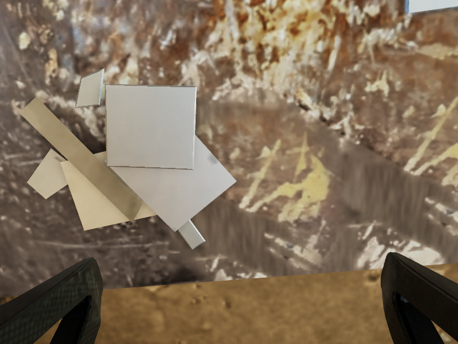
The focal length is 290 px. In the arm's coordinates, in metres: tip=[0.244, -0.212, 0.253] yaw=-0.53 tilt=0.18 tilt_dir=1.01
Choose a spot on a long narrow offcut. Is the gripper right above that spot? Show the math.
Long narrow offcut: pixel (101, 181)
Going straight down, the gripper lands at: (233, 154)
Offset right in the image ≈ -0.125 m
Offset up in the image ≈ -0.021 m
Image right, in the arm's axes = (cos(yaw), sin(yaw)) = (cos(-0.53), sin(-0.53)) = (0.863, -0.506)
Image up, in the arm's axes = (-sin(yaw), cos(yaw)) = (0.506, 0.863)
Move = offset right × image right + offset up × image up = -0.125 × (0.863, -0.506) + (-0.021) × (0.506, 0.863) = (-0.119, 0.045) m
New position = tip + move = (0.244, -0.212) + (-0.119, 0.045) = (0.125, -0.167) m
Length of the move = √((-0.119)² + 0.045²) = 0.127 m
Lined up (within 0.02 m)? 0.127 ≥ 0.02, so no
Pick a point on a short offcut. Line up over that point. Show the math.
Short offcut: pixel (89, 87)
Going straight down, the gripper lands at: (233, 154)
Offset right in the image ≈ -0.126 m
Offset up in the image ≈ 0.064 m
Image right, in the arm's axes = (cos(yaw), sin(yaw)) = (cos(-0.53), sin(-0.53)) = (0.863, -0.506)
Image up, in the arm's axes = (-sin(yaw), cos(yaw)) = (0.506, 0.863)
Move = offset right × image right + offset up × image up = -0.126 × (0.863, -0.506) + 0.064 × (0.506, 0.863) = (-0.076, 0.119) m
New position = tip + move = (0.244, -0.212) + (-0.076, 0.119) = (0.168, -0.093) m
Length of the move = √((-0.076)² + 0.119²) = 0.141 m
Lined up to begin with (within 0.02 m)? 0.141 ≥ 0.02, so no
